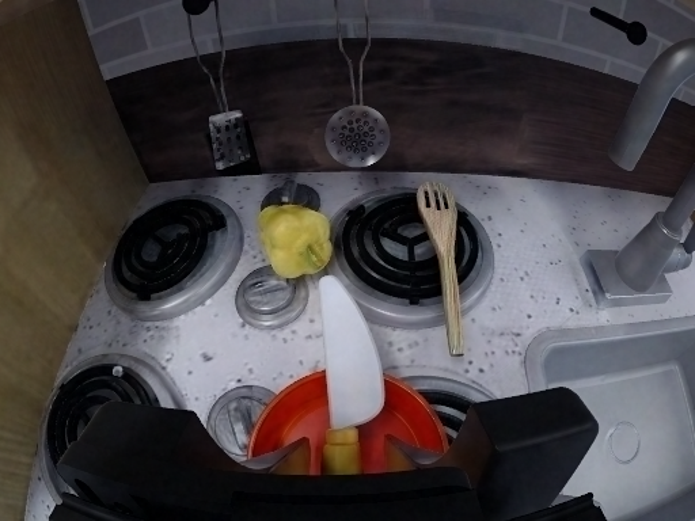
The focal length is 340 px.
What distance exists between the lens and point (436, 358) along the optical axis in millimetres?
206

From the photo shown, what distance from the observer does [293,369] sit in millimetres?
206

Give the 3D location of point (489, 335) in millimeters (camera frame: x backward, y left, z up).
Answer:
(-214, -96, -51)

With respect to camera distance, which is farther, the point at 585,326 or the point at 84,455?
the point at 585,326

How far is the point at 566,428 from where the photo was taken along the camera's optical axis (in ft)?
0.126

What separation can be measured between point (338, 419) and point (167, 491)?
0.122 metres

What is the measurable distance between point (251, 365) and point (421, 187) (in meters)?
0.191

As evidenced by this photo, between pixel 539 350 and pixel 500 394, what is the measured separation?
0.043 m

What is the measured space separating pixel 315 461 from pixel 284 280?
0.119 metres

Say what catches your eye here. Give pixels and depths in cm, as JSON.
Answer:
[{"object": "tap spout", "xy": [648, 111], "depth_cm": 11.3}, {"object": "yellow bell pepper", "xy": [292, 225], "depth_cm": 21.2}, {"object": "toy utensil", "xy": [346, 342], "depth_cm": 15.9}, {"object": "wooden utensil", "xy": [440, 229], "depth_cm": 24.4}, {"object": "turner", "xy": [216, 121], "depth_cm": 22.6}, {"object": "stove knob", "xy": [272, 292], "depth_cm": 22.9}]

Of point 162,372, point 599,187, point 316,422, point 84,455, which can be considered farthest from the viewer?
point 599,187

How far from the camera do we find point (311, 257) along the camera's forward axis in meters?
0.215

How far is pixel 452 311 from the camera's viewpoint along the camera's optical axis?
201 millimetres

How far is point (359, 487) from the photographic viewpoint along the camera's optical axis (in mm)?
33

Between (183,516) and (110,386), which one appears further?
(110,386)

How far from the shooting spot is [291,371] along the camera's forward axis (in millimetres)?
205

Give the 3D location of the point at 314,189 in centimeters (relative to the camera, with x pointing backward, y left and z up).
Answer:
(-31.4, 3.1, 6.7)

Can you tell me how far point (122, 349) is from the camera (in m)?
0.214
